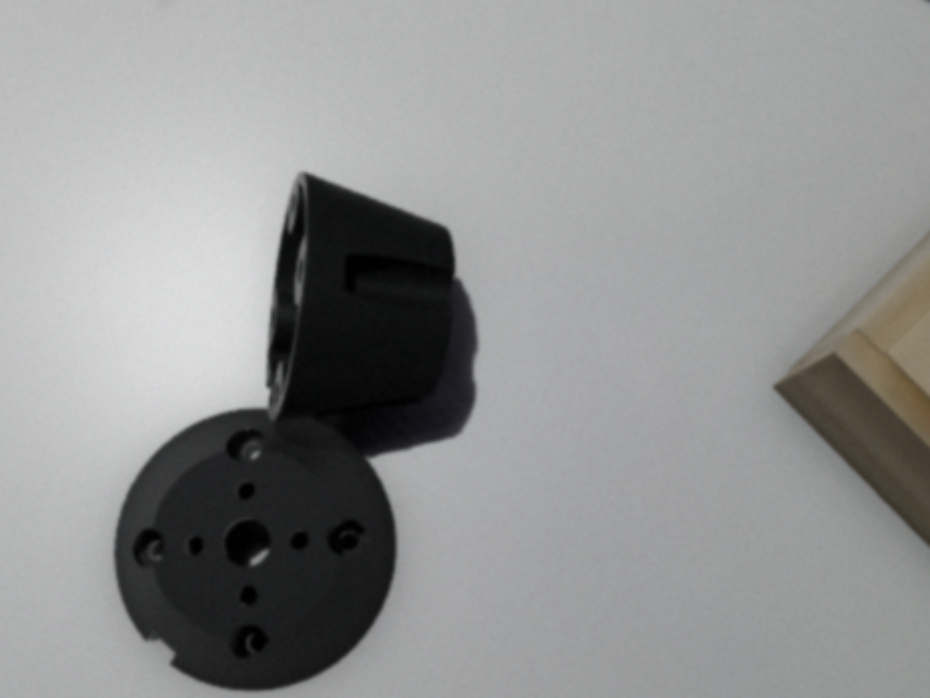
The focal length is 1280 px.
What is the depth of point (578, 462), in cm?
34.7
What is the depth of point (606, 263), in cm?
35.8
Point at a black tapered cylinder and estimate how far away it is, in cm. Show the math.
Location: (343, 293)
Edges: (351, 411), (373, 199)
Span in the image = √((373 - 351)² + (411 - 199)²) = 213 px
Actual span ≈ 5.2 cm
Depth = focal length · actual span / span in the image = 1280 · 5.2 / 213 = 31.2 cm
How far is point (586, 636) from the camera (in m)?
0.338
